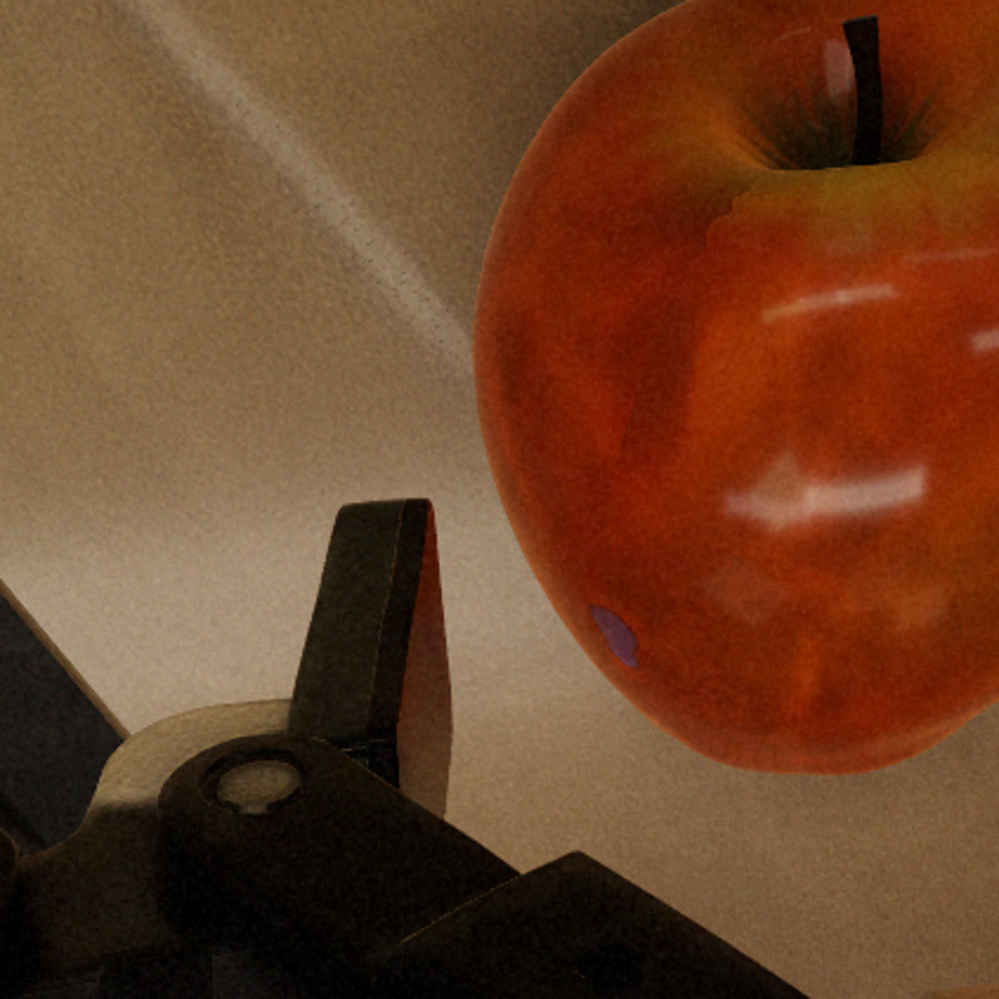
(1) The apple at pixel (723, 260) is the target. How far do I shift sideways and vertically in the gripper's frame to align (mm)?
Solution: 18 left, 21 up
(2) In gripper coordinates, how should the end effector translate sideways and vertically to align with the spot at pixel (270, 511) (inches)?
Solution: 2.7 left, 1.4 down
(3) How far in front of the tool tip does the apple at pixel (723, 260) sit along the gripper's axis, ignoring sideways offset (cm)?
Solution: 1.0
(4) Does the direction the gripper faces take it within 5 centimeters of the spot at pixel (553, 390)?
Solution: yes
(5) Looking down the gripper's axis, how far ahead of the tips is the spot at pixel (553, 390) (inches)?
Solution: 0.7
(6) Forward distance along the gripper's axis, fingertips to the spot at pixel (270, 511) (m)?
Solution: 0.079
